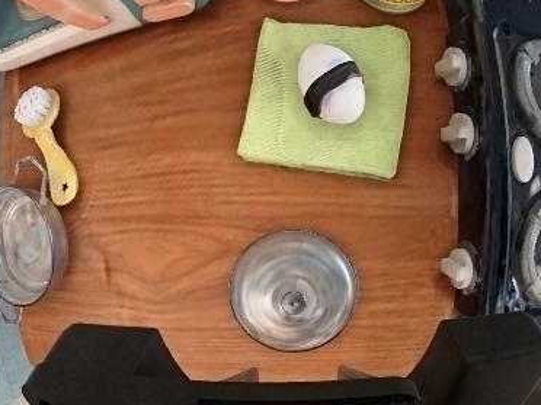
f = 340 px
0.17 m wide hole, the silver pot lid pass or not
Yes
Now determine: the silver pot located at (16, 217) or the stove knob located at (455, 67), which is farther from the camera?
The silver pot
